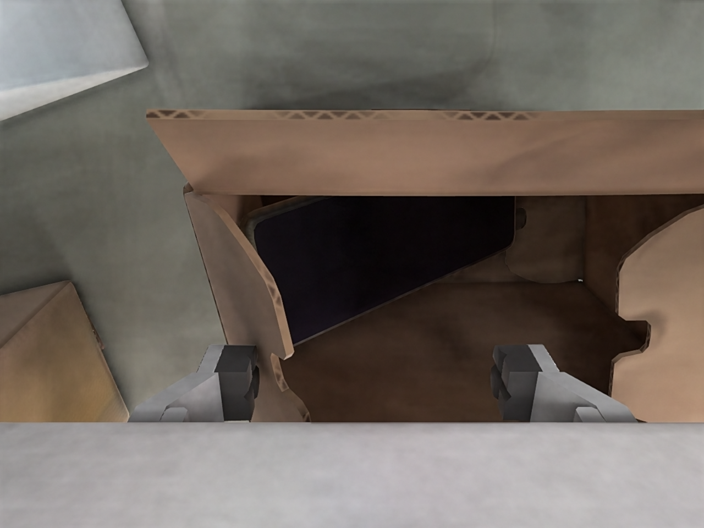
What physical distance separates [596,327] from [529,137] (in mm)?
199

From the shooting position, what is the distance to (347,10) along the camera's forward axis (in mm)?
286

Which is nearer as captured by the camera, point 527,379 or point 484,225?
point 527,379

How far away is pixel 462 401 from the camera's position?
24.0 centimetres

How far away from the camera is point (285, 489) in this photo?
0.10 metres

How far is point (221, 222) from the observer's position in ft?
0.50

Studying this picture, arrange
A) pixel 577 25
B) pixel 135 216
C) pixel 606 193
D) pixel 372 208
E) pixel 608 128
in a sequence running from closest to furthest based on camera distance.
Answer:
pixel 608 128, pixel 606 193, pixel 372 208, pixel 577 25, pixel 135 216

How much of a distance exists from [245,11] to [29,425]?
0.24 meters

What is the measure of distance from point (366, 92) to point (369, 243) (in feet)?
0.30

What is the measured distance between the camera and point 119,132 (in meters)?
0.30

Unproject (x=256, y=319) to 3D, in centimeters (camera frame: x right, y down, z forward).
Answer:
(-2.9, 1.7, 16.1)

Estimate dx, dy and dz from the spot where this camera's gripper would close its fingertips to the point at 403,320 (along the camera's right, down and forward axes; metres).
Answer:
(0.022, 0.001, 0.131)

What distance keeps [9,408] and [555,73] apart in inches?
13.34

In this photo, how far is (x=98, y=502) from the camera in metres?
0.10

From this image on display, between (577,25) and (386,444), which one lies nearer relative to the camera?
(386,444)

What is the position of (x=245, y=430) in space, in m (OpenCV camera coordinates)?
(-0.024, 0.037, 0.119)

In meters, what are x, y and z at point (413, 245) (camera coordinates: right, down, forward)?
(0.034, -0.010, 0.290)

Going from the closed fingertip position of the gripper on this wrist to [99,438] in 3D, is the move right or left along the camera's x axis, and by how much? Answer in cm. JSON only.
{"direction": "left", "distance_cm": 6.2}

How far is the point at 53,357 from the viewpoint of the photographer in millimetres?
303

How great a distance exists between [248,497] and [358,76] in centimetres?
24.9

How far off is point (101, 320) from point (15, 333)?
0.08 metres

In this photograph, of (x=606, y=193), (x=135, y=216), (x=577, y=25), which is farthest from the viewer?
(x=135, y=216)

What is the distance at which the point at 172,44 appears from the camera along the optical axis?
0.29 m

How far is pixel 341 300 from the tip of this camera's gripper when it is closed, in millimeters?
102

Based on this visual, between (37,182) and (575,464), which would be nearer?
(575,464)

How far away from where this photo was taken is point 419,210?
0.28m

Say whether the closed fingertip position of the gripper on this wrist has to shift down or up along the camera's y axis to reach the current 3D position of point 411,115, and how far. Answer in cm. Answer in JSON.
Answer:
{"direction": "up", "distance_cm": 6.7}
